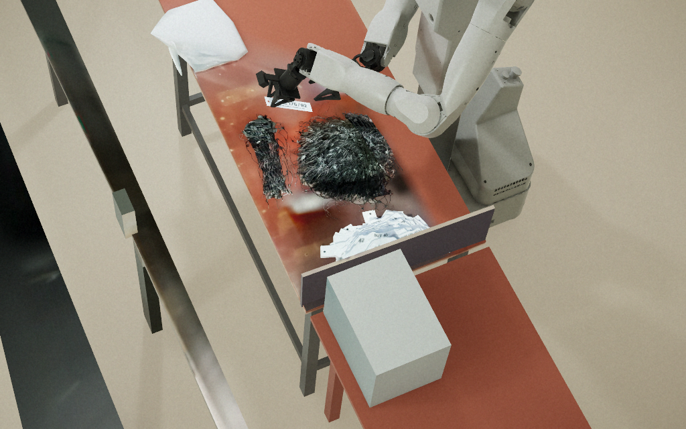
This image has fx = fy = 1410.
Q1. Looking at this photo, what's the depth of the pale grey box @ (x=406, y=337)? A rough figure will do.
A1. 3.9m

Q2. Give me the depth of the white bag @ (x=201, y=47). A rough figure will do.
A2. 4.6m

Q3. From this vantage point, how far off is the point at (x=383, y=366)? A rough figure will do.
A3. 3.9m

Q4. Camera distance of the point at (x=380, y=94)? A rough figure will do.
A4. 4.0m

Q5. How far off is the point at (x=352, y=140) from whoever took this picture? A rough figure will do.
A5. 4.4m

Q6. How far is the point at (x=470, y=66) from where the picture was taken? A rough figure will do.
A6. 3.9m

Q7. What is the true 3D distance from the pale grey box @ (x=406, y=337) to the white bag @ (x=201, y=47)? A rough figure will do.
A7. 1.3m

